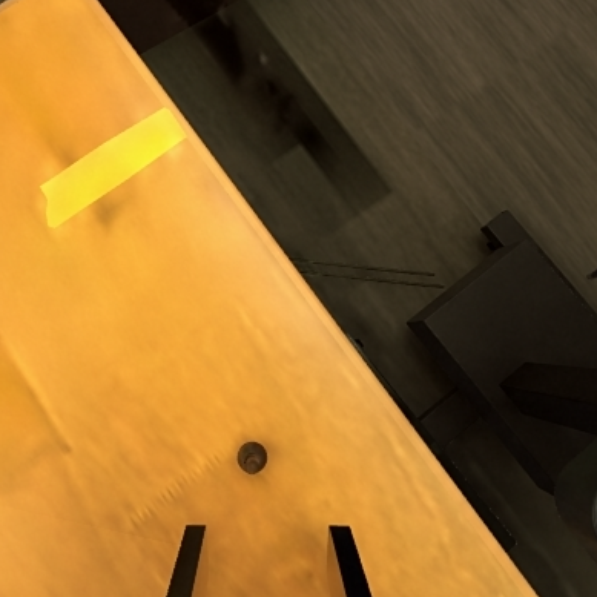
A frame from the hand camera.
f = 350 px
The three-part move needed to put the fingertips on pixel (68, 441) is 100 mm to the left, 5 mm up and 58 mm forward.
